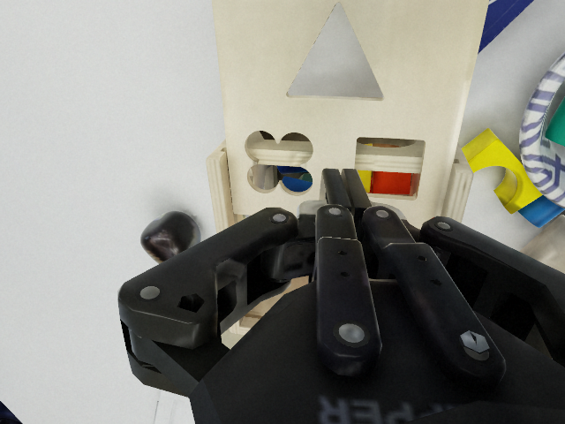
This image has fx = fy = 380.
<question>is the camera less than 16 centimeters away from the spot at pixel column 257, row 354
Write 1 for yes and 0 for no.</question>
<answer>1</answer>
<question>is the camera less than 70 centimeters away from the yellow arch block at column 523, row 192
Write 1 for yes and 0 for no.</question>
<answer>1</answer>
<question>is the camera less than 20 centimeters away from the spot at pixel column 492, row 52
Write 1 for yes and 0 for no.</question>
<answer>0</answer>
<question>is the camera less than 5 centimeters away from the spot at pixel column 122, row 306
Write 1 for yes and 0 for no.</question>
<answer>0</answer>
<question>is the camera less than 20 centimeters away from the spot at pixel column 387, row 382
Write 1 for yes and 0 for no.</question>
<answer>1</answer>
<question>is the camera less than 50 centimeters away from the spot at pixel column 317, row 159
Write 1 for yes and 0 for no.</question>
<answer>1</answer>
